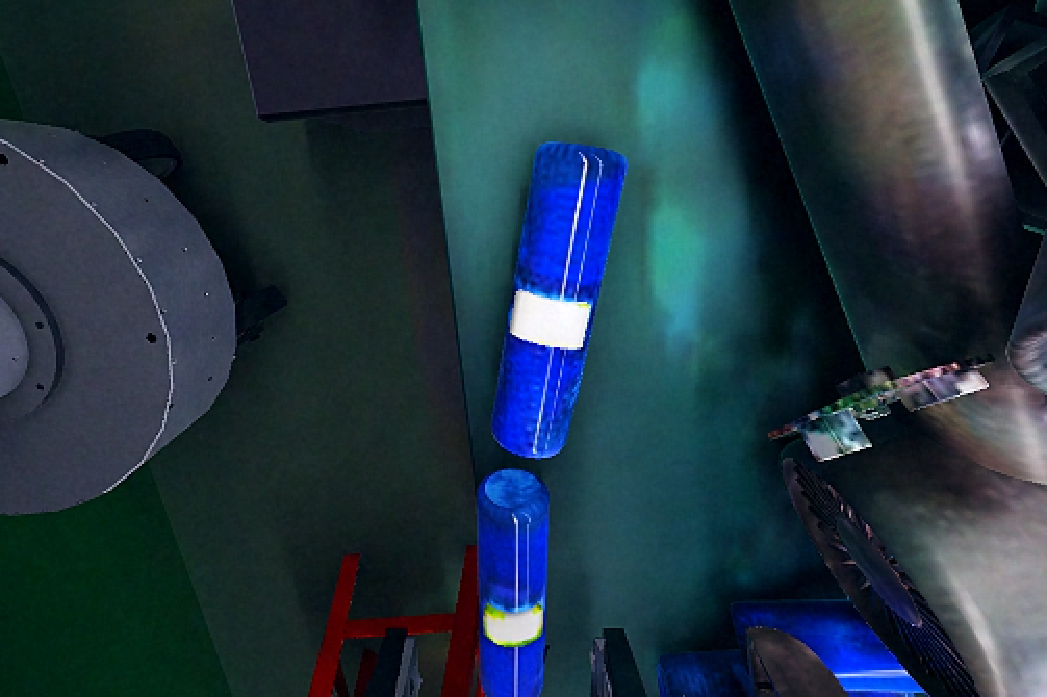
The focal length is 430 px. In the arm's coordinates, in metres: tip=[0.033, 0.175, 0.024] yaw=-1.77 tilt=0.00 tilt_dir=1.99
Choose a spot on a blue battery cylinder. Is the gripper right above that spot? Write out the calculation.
Blue battery cylinder: at (502, 635)
Spot straight below the gripper: (504, 622)
Gap right in the picture ≈ -0.001 m
Gap up in the picture ≈ -0.004 m
Picture right, in the arm's axes = (cos(yaw), sin(yaw)) = (cos(-1.77), sin(-1.77)) = (-0.198, -0.980)
Picture up, in the arm's axes = (-sin(yaw), cos(yaw)) = (0.980, -0.198)
Move = gap right × picture right + gap up × picture up = -0.001 × (-0.198, -0.980) + (-0.004) × (0.980, -0.198) = (-0.004, 0.002) m
New position = tip + move = (0.033, 0.175) + (-0.004, 0.002) = (0.029, 0.177) m
Length of the move = √((-0.004)² + 0.002²) = 0.004 m
Lined up (within 0.02 m)? 0.004 < 0.02, so yes
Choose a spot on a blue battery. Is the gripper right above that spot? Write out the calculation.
Blue battery: at (556, 250)
Spot straight below the gripper: (504, 622)
Gap right in the picture ≈ 0.009 m
Gap up in the picture ≈ 0.087 m
Picture right, in the arm's axes = (cos(yaw), sin(yaw)) = (cos(-1.77), sin(-1.77)) = (-0.198, -0.980)
Picture up, in the arm's axes = (-sin(yaw), cos(yaw)) = (0.980, -0.198)
Move = gap right × picture right + gap up × picture up = 0.009 × (-0.198, -0.980) + 0.087 × (0.980, -0.198) = (0.083, -0.026) m
New position = tip + move = (0.033, 0.175) + (0.083, -0.026) = (0.116, 0.149) m
Length of the move = √(0.083² + (-0.026)²) = 0.087 m
Lined up (within 0.02 m)? 0.087 ≥ 0.02, so no
